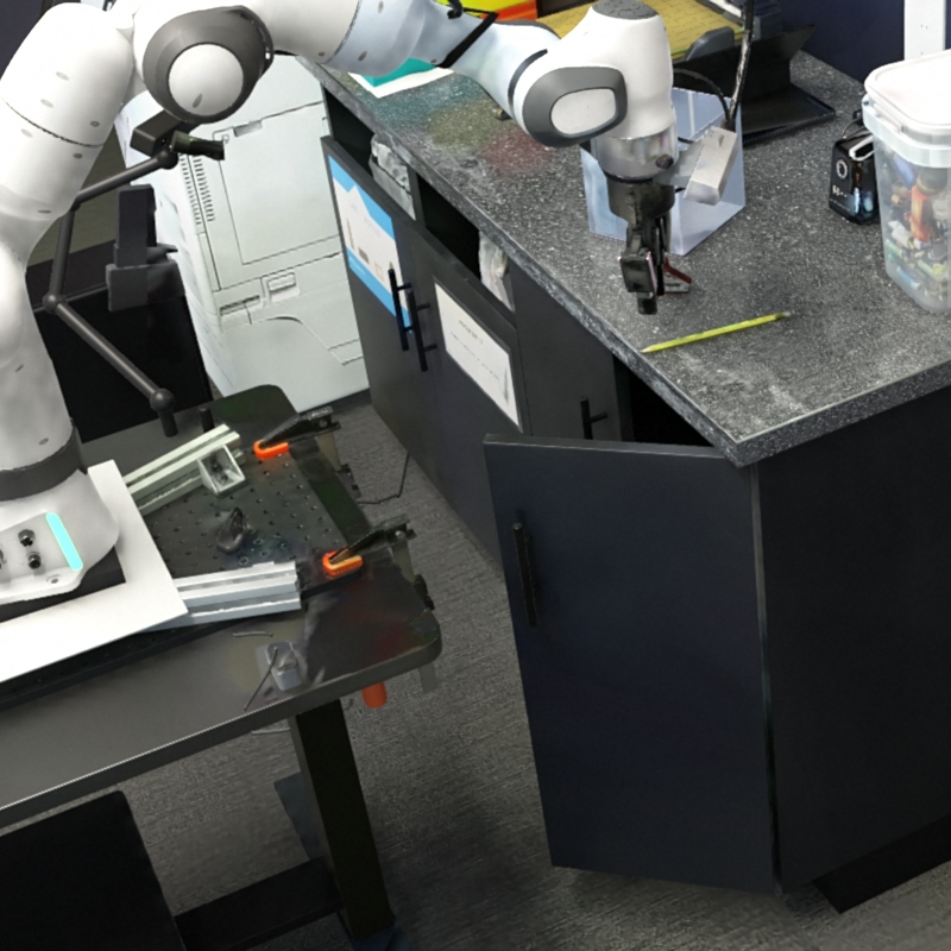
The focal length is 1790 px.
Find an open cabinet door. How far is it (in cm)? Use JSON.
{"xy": [610, 575], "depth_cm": 212.7}
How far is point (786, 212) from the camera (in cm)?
233.6
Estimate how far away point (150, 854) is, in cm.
272.7
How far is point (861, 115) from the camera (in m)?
2.502
